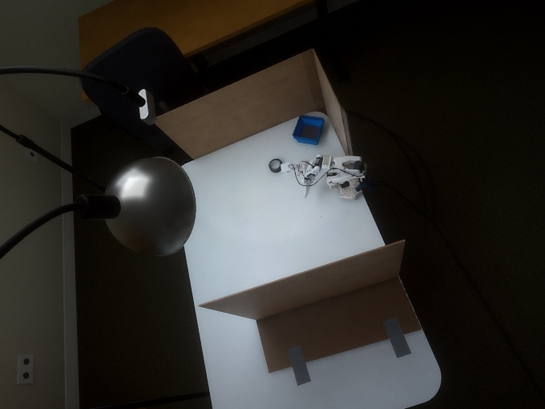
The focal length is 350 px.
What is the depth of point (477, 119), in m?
2.181
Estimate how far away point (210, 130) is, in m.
1.485
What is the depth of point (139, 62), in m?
1.566
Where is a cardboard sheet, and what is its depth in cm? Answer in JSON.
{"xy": [330, 310], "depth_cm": 124.0}
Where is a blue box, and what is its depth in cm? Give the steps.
Location: (308, 124)
Edges: (294, 127), (322, 131)
Apparent size = √((322 - 294)² + (131 - 127)²) = 28 px
Actual size ≈ 12.2 cm
Depth = focal length × actual size / apparent size = 350 × 12.2 / 28 = 152.5 cm
